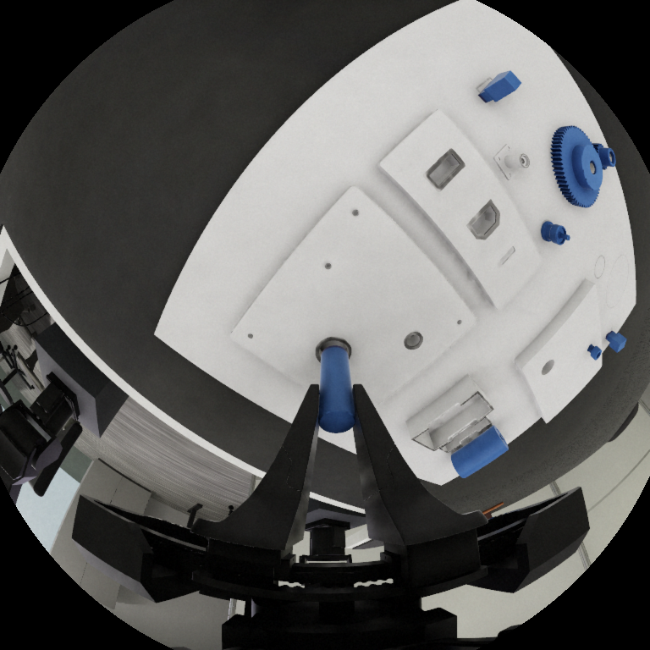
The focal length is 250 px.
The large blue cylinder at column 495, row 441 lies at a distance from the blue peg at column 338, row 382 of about 19.9 cm.
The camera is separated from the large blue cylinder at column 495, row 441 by 18.4 cm.
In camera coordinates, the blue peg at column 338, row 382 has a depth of 11.0 cm.
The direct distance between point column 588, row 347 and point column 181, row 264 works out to 36.0 cm.
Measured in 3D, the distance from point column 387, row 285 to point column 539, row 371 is 16.8 cm.
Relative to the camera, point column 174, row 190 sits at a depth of 11.2 cm.
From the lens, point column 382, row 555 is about 6.1 cm away.
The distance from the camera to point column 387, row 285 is 12.7 cm.
